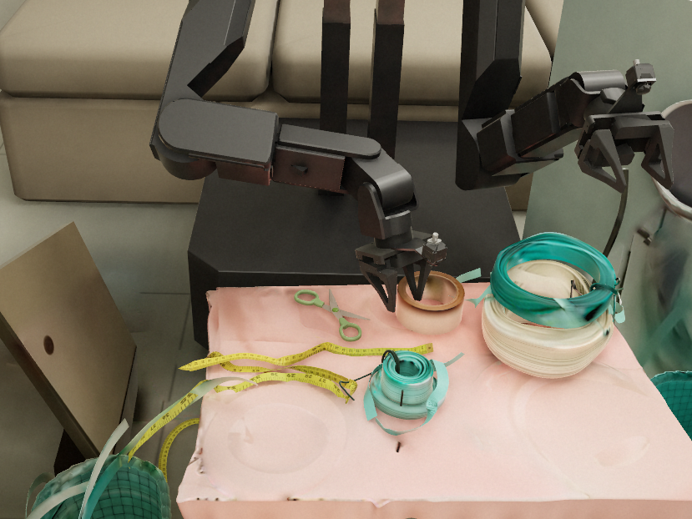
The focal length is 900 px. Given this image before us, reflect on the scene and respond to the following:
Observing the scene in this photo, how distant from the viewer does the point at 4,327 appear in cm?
121.4

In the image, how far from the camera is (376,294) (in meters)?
1.44

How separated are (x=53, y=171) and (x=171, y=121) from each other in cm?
97.4

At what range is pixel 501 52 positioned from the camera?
1430mm

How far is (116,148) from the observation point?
2096 millimetres

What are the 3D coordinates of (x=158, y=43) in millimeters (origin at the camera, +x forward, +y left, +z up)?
(1960, 410, 471)

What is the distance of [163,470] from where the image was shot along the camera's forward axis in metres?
1.51

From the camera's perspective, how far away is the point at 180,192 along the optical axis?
2166 millimetres

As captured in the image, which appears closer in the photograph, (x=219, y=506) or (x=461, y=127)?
(x=219, y=506)

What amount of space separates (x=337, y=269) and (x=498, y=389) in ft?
1.35

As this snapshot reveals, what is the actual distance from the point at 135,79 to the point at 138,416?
30.56 inches

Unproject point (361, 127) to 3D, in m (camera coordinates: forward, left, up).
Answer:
(2.026, -0.035, 0.296)

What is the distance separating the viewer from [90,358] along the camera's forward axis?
1.43 meters

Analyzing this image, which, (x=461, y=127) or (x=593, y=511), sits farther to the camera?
(x=461, y=127)

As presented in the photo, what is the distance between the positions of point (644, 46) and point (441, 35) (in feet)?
2.17

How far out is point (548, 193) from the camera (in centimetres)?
172.7

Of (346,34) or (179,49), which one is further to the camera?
(346,34)
